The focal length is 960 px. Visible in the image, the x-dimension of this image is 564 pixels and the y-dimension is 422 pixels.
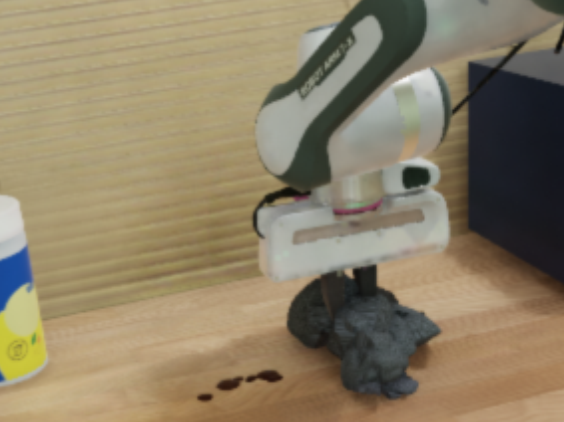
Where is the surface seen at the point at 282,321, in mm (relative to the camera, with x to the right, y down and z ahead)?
(-1, 135, 1169)

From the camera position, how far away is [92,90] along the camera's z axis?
119.5 centimetres

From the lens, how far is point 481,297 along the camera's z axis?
1.200 m

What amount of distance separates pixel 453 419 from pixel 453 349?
0.150 meters

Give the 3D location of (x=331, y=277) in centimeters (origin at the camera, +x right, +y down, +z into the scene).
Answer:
(5.1, 7.1, 102.3)

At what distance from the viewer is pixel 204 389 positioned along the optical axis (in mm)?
1014

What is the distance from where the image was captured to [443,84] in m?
0.888

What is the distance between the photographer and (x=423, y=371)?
1.027 m

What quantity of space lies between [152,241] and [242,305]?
15.5cm

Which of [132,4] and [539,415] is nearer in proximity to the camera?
[539,415]

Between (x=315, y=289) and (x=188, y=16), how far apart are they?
393 millimetres

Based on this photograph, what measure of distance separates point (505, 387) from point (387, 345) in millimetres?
122

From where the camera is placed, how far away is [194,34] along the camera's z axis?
1.226 meters

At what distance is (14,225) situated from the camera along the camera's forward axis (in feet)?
3.338

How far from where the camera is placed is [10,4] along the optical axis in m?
1.132
